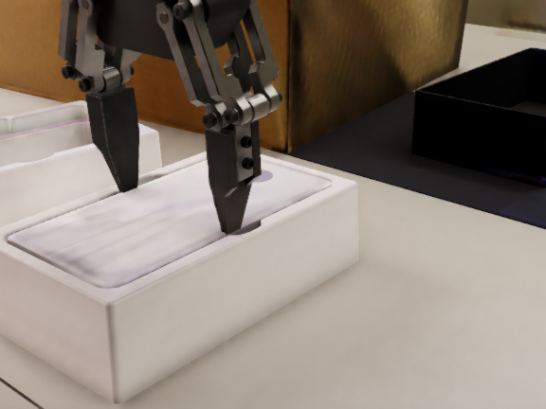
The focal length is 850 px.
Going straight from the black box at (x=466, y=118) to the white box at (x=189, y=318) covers 29cm.
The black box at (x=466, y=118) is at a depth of 58cm.
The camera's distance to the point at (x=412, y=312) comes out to 41cm.
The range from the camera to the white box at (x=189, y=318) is 36cm.
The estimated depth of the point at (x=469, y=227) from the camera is 50cm.
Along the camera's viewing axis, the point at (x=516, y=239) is 49cm out.
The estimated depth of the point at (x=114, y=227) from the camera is 39cm.
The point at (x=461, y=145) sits 59cm from the camera.
